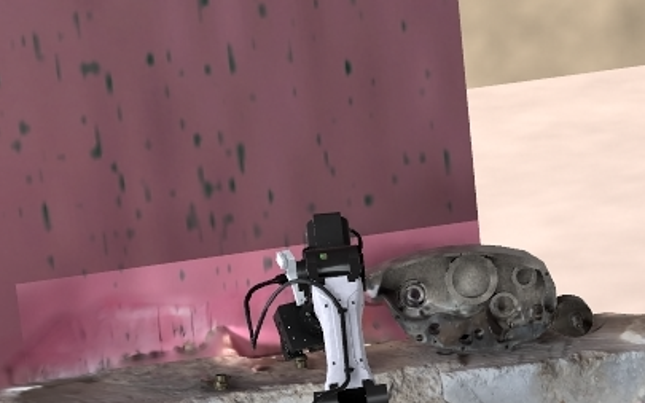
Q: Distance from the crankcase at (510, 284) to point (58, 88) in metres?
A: 0.66 m
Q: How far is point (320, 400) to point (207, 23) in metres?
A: Around 0.64 m.
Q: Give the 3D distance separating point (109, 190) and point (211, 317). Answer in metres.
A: Roughly 0.23 m in a straight line.
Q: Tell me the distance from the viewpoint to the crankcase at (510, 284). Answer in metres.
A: Roughly 4.30 m from the viewpoint.
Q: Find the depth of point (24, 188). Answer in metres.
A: 4.25 m, roughly.
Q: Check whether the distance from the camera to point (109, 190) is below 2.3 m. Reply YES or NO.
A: NO.
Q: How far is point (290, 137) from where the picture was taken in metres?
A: It's roughly 4.28 m from the lens.
